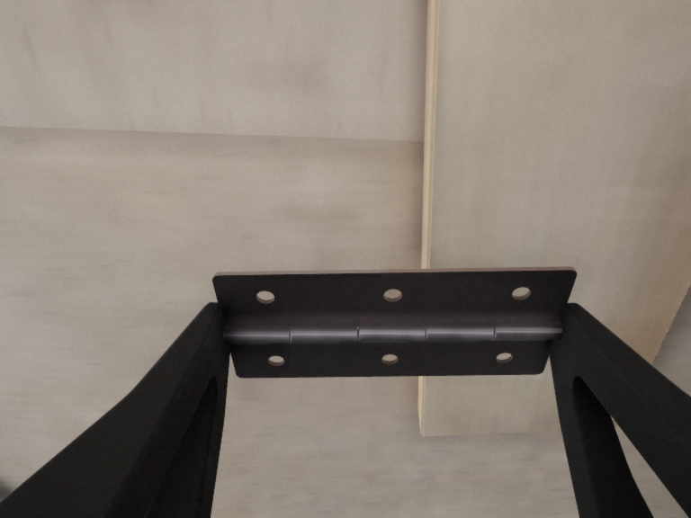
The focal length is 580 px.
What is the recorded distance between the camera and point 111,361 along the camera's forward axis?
0.234m

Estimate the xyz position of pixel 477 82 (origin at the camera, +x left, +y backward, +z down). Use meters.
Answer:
(-0.031, -0.136, -0.041)

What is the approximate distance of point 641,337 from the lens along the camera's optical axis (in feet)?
0.661

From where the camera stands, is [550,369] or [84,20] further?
[550,369]

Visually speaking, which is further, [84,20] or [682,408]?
[84,20]

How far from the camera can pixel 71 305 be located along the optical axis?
0.211 m

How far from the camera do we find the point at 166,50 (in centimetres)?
14.5

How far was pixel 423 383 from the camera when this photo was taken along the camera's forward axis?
22.1 centimetres

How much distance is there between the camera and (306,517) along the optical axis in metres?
0.338

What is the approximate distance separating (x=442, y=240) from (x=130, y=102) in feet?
0.307

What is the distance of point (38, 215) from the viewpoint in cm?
18.2

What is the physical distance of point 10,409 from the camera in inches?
10.17

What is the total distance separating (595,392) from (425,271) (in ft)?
0.125

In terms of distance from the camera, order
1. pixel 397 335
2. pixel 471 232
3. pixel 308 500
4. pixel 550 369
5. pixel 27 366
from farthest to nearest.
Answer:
pixel 308 500
pixel 27 366
pixel 550 369
pixel 471 232
pixel 397 335

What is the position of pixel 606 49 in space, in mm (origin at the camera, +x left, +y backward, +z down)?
(-58, -131, -47)

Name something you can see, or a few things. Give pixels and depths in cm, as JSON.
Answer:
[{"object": "large dark hinge", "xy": [458, 305], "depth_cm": 12.0}]

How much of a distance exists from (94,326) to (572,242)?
0.170 metres

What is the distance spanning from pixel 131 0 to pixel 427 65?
0.236 feet
